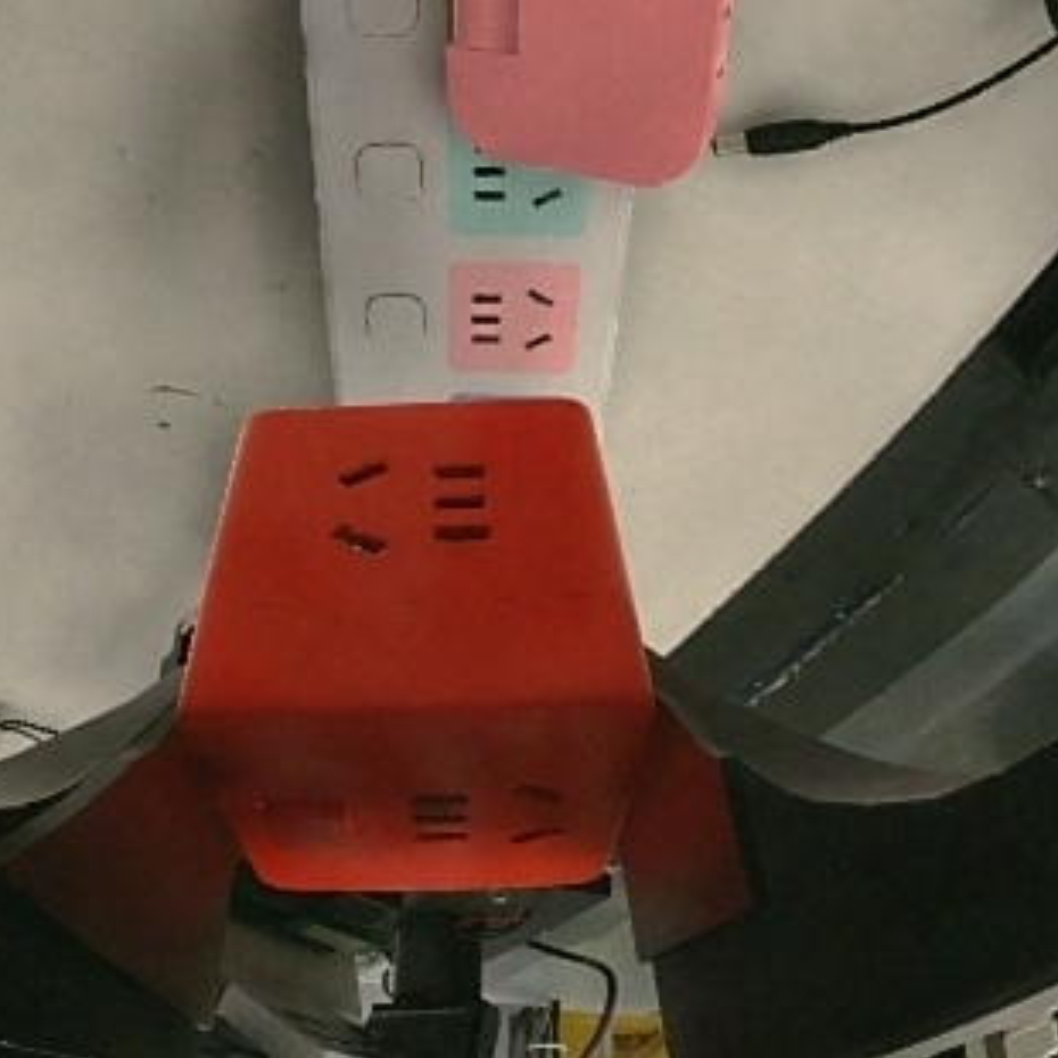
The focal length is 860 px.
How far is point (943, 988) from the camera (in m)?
0.042
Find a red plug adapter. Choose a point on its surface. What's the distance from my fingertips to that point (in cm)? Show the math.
Where the fingertips would meet: at (424, 626), depth ≈ 14.2 cm
Red plug adapter: at (383, 752), depth ≈ 10.4 cm
Forward = object depth - fingertip depth = 10.4 - 14.2 = -3.8 cm
Right of the fingertips ≈ -0.5 cm
Down from the fingertips ≈ 1.0 cm
Total distance = √(forward² + right² + down²) = √((-3.8)² + (-0.5)² + 1.0²) = 4.0 cm
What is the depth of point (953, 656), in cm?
36.9
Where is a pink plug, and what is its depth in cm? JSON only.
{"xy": [636, 29], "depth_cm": 14.4}
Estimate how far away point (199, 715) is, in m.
0.099
